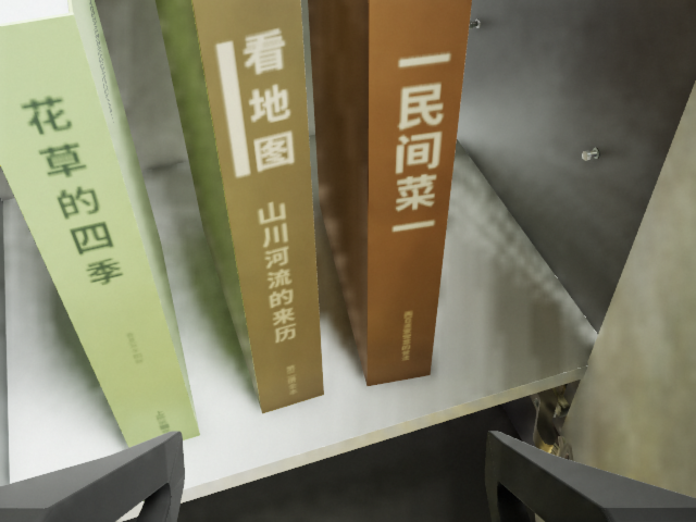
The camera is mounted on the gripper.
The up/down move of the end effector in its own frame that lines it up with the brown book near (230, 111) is 72 millimeters up.
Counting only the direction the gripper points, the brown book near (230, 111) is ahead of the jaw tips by 131 millimeters.
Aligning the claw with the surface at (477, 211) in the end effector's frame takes 103 millimeters to the right and 30 millimeters down.
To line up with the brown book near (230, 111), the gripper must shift left.
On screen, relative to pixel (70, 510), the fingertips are higher.
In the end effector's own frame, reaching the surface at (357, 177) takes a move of 8 millimeters to the right, 33 millimeters up and 199 millimeters forward.
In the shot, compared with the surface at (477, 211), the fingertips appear lower.
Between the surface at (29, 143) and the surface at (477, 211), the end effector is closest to the surface at (29, 143).
